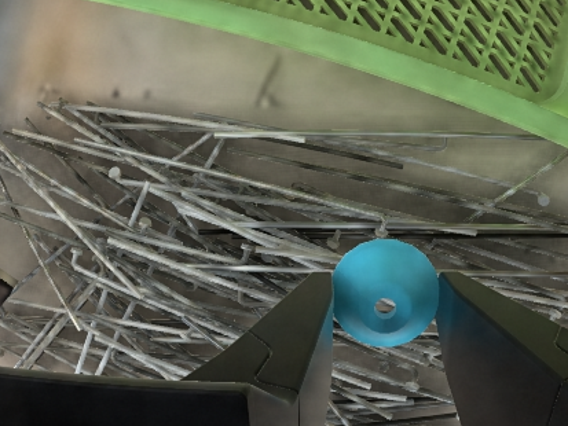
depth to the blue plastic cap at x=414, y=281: 99 mm
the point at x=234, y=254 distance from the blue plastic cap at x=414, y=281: 150 mm
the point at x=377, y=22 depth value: 232 mm
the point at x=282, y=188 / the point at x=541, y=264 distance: 129 mm
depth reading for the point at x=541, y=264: 231 mm
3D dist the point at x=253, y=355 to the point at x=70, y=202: 215 mm
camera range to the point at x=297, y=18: 234 mm
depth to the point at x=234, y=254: 241 mm
